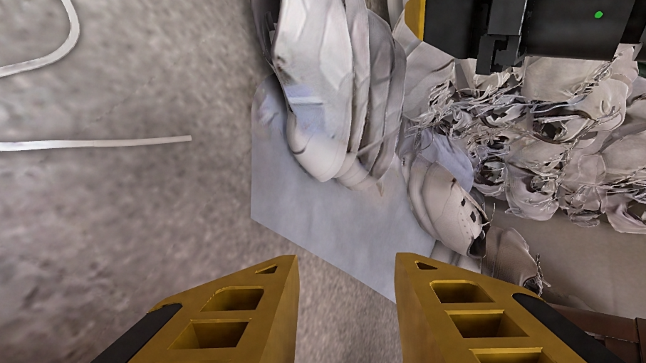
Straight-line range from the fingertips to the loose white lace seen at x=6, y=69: 24.9 cm.
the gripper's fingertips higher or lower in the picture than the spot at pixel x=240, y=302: Higher.
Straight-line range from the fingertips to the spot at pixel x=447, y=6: 19.2 cm.
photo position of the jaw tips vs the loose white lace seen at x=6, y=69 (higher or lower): Lower.
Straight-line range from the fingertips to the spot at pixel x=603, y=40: 18.9 cm.
